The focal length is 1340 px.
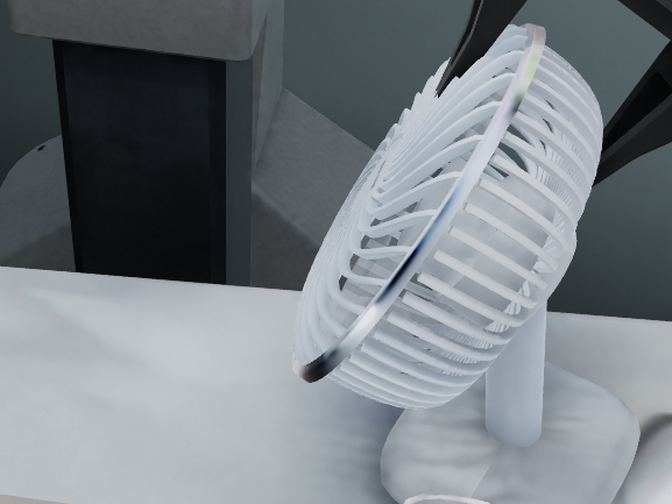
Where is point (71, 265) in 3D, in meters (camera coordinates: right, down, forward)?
(-0.252, 0.013, 1.281)

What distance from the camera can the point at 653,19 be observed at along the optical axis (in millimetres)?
495

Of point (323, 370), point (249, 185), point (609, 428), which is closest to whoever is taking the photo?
point (323, 370)

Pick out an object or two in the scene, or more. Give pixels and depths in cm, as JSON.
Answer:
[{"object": "white desk fan", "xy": [468, 229], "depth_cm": 54.0}]

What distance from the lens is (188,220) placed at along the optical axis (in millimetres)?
1007

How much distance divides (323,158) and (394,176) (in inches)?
32.01

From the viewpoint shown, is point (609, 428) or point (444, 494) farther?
point (609, 428)

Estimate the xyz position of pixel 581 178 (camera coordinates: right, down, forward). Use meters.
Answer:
(0.092, -0.027, 0.505)

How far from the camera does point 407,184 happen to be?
1.640 feet

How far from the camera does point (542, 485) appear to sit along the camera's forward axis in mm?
596

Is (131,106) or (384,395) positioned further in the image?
(131,106)

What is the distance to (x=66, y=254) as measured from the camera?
4.193 ft

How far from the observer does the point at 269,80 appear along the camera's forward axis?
126.1 centimetres

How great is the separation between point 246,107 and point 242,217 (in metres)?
0.10

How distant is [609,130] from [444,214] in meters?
0.11

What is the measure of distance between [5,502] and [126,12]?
38.1 centimetres

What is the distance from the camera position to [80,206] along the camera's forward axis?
3.326 feet

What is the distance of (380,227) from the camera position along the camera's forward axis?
0.50 meters
